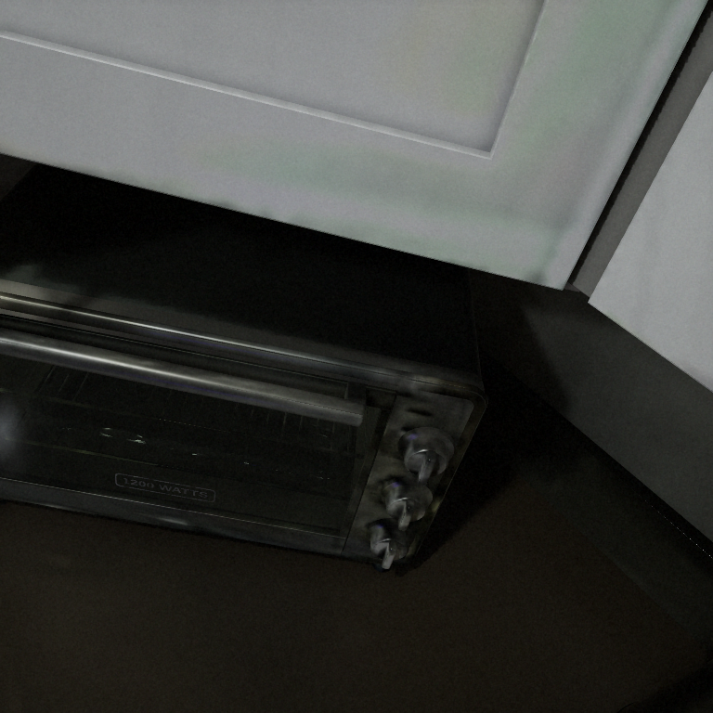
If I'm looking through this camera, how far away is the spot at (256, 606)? 0.649 meters.
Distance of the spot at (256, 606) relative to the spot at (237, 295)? 0.305 meters.
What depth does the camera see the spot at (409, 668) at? 0.634 meters.
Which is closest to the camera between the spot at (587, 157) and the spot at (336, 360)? The spot at (587, 157).
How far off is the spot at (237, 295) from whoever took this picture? 0.551 meters.
